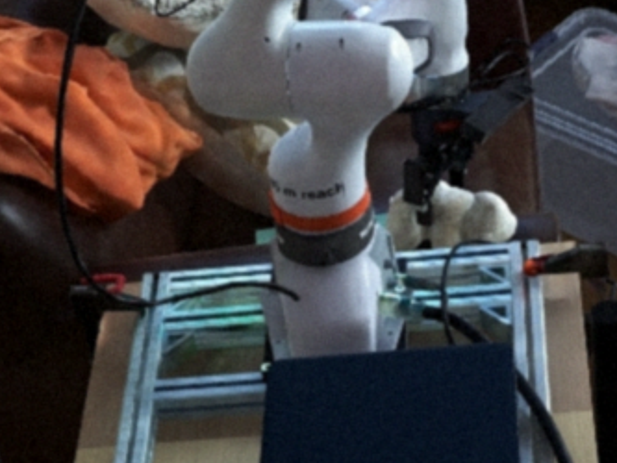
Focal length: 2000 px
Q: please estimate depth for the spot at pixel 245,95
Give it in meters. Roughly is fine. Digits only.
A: 2.2
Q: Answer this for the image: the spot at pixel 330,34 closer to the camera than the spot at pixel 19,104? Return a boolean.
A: True
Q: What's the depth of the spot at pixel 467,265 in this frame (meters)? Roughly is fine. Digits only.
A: 2.5
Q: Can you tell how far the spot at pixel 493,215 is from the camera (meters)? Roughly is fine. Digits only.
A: 2.6
